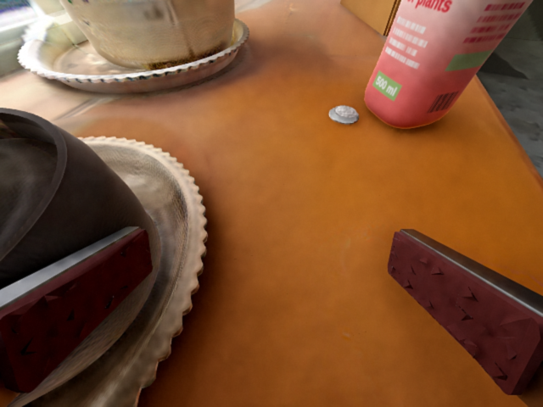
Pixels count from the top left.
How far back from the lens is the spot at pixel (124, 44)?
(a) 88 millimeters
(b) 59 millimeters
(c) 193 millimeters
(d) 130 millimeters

c

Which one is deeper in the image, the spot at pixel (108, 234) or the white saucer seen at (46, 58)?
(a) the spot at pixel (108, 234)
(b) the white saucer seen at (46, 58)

b

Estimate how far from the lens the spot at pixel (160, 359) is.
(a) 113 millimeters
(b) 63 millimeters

b

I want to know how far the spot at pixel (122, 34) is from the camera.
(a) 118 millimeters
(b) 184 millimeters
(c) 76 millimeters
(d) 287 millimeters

b

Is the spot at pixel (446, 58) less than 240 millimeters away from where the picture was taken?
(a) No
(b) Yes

b

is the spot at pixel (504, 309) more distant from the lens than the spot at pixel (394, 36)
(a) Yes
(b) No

b

